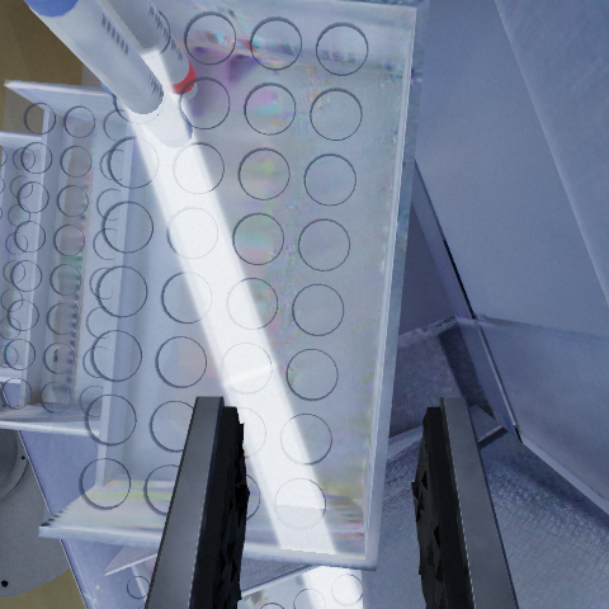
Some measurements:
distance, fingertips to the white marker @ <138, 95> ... 10.5 cm.
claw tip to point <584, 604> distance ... 11.8 cm.
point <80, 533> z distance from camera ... 18.9 cm.
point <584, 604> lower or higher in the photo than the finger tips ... Lower.
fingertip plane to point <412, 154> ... 9.3 cm.
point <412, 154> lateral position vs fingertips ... 2.1 cm to the right.
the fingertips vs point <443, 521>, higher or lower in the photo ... Higher.
